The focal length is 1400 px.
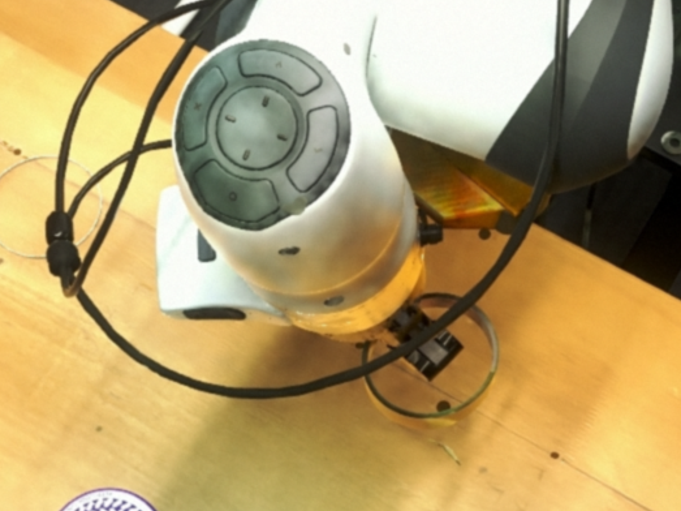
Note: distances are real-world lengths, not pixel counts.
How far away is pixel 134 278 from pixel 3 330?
9.4 centimetres

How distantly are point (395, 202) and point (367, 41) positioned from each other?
0.067 metres

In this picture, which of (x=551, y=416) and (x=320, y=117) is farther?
(x=551, y=416)

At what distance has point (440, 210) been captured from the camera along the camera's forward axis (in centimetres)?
68.4

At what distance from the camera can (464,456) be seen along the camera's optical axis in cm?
90.2

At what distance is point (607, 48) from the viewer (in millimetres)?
536

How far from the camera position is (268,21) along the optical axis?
1.785 ft

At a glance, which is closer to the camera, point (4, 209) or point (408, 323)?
point (408, 323)

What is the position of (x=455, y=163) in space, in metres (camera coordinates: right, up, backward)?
(0.056, 0.045, -0.685)

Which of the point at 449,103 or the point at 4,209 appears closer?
the point at 449,103

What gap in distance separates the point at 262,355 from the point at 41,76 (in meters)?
0.278

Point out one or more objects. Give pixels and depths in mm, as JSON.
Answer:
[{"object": "tape roll", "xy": [478, 320], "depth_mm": 849}]

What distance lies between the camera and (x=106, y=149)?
1006mm

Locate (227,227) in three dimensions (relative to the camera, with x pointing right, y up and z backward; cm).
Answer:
(-4.3, 1.1, -53.3)

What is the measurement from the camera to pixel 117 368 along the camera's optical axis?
3.056ft

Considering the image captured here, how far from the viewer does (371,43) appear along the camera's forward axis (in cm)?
56.8

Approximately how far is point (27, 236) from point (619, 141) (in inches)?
20.92

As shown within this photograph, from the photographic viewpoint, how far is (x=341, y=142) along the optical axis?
0.518 meters
